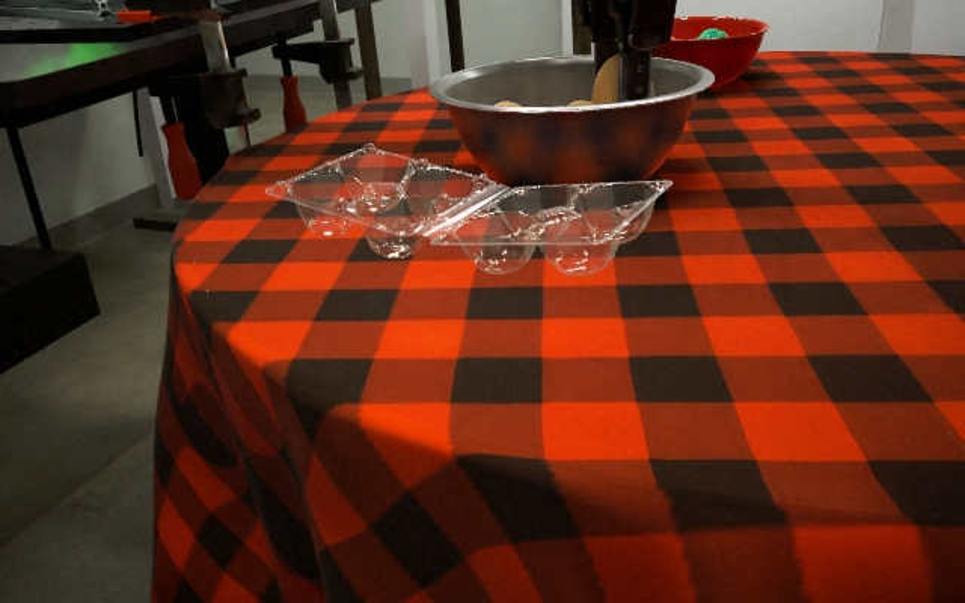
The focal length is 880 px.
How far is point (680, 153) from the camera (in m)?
0.702
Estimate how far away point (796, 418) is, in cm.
35.3
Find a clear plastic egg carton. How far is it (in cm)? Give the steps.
Pixel: (425, 202)
Opposite edges: (268, 188), (638, 234)
Size in pixels = √((638 − 268)² + (234 − 188)²) = 373 px
Real size ≈ 22.4 cm
Depth = focal length × real size ÷ size in pixels = 880 × 22.4 ÷ 373 = 52.8 cm
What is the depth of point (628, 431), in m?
0.351
